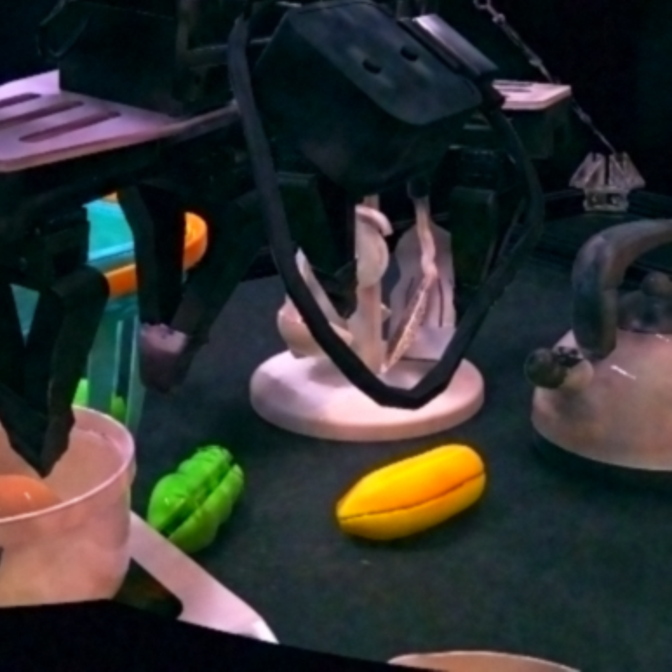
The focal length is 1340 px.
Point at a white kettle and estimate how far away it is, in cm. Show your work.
Pixel: (622, 371)
Opposite edges: (598, 233), (598, 482)
Size in the image = 482 − 233 = 249 px
True size ≈ 12.5 cm
Depth = focal length × true size / size in the image = 1340 × 12.5 / 249 = 67.3 cm
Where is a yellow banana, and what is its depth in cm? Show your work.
Pixel: (450, 469)
Opposite edges: (399, 461), (423, 528)
Size in the image = √((423 − 399)² + (528 − 461)²) = 71 px
True size ≈ 3.3 cm
Depth = focal length × true size / size in the image = 1340 × 3.3 / 71 = 62.3 cm
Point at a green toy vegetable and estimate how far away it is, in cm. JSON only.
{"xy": [188, 538], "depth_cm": 60.8}
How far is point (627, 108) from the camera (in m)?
1.229
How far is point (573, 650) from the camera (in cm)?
53.0
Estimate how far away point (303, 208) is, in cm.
62.7
